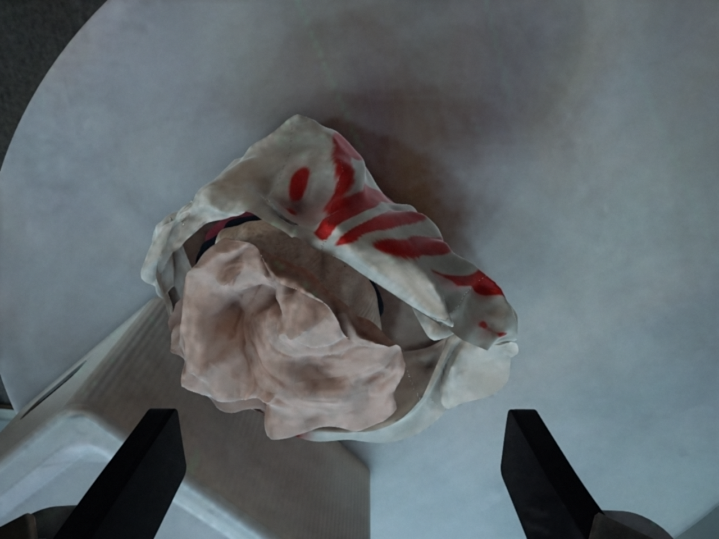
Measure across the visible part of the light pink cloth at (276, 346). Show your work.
Real size ≈ 19.0 cm
Edge pixels: (183, 293), (393, 413)
Apparent size = sqrt((393 - 183)^2 + (413 - 293)^2) = 242 px
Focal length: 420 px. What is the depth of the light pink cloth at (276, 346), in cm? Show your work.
Distance = focal length * real size / apparent size = 420 * 19.0 / 242 = 33.0 cm
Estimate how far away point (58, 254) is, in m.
0.430
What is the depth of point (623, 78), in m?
0.380
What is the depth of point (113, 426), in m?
0.316
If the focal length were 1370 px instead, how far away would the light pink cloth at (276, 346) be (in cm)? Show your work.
Distance = focal length * real size / apparent size = 1370 * 19.0 / 242 = 107.6 cm
